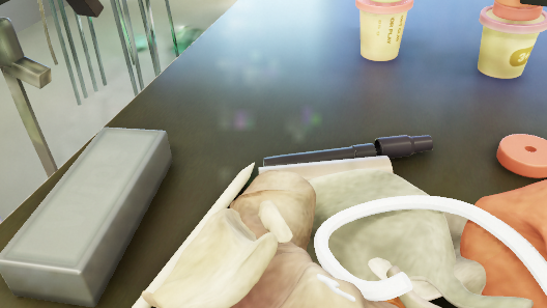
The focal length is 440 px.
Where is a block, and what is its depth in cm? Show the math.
Pixel: (116, 183)
Opposite edges: (32, 298), (166, 133)
Apparent size = sqrt((166 - 32)^2 + (298 - 133)^2) = 213 px
Real size: about 13.1 cm
Depth = focal length * real size / apparent size = 440 * 13.1 / 213 = 27.1 cm
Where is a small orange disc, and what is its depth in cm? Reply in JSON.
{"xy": [539, 154], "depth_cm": 29.8}
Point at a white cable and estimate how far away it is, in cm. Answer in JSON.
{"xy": [546, 278], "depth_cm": 16.6}
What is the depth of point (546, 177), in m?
0.295
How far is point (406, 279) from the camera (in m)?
0.162
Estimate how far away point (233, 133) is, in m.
0.365
